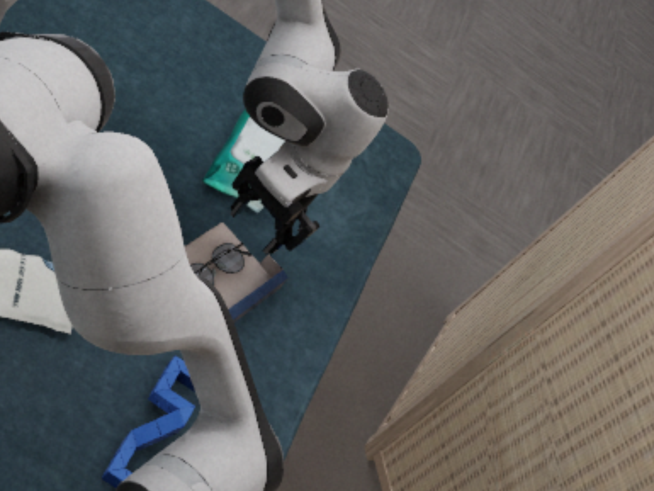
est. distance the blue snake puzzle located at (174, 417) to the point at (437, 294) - 5 ft
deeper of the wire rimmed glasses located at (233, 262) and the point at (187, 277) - The wire rimmed glasses located at (233, 262)
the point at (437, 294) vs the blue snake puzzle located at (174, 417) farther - The point at (437, 294)
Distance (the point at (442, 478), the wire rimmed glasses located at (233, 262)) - 3 ft
